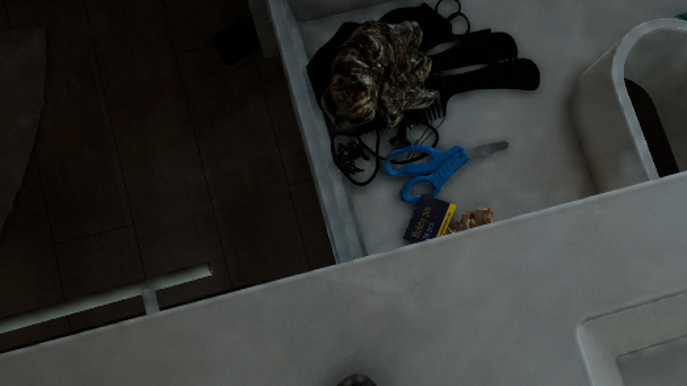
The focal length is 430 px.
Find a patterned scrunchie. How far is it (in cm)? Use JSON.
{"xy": [373, 61], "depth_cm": 40.2}
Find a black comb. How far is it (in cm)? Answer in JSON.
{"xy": [466, 51], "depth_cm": 46.4}
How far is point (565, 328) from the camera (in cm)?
17.8
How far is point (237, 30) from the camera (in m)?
1.022
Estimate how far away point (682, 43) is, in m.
0.419
